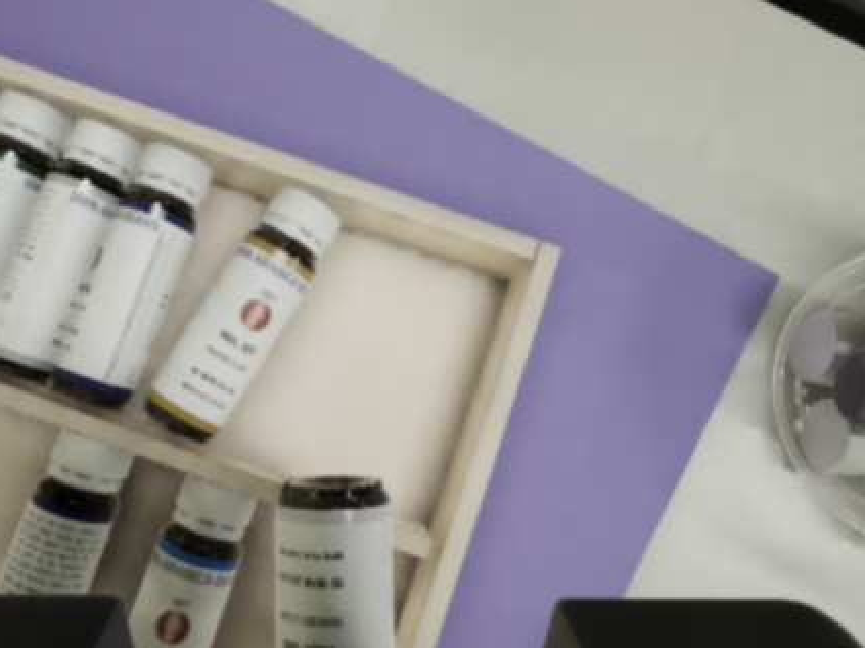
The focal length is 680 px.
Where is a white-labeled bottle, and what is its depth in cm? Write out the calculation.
Pixel: (90, 344)
Edge pixels: (84, 402), (166, 194)
Span in the image = √((166 - 84)² + (402 - 194)²) = 224 px
Actual span ≈ 6.4 cm
Distance = focal length · actual span / span in the image = 680 · 6.4 / 224 = 19.4 cm
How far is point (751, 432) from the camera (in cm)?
21.5
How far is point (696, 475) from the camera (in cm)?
21.4
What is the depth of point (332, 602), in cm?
12.9
